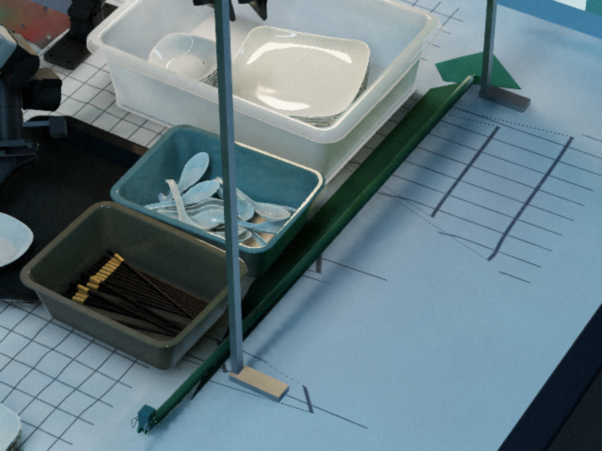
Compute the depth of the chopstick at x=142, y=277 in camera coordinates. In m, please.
Approximately 2.97 metres

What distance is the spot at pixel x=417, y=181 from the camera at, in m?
Approximately 3.16 metres

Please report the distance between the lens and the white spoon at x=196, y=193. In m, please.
Approximately 3.11 metres

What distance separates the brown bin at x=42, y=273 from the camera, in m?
Approximately 2.90 metres

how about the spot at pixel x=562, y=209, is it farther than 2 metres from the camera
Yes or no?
Yes

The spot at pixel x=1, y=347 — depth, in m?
Approximately 2.88 metres

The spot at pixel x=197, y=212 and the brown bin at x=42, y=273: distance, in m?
Approximately 0.30 metres

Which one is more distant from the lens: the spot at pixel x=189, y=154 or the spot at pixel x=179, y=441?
The spot at pixel x=189, y=154

